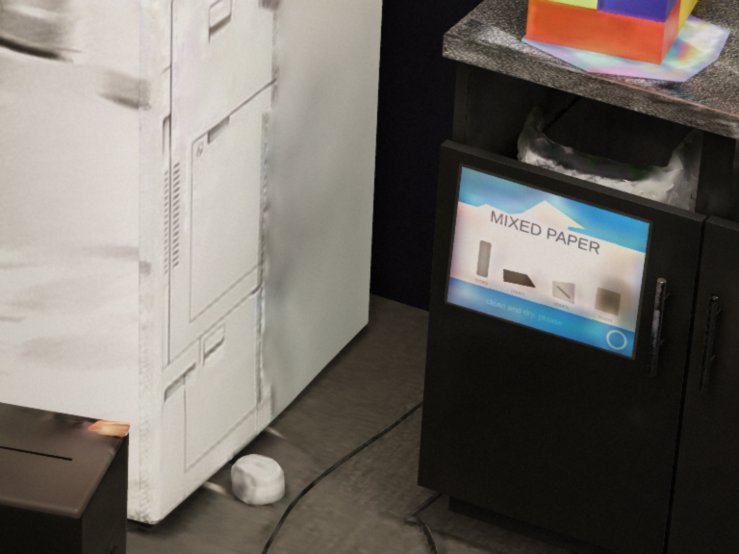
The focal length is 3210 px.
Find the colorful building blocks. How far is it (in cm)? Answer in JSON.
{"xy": [651, 45], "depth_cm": 435.3}
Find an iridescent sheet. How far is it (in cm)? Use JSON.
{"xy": [693, 40], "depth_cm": 443.5}
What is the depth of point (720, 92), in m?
4.311
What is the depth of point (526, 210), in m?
4.494
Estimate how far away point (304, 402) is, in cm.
516.8
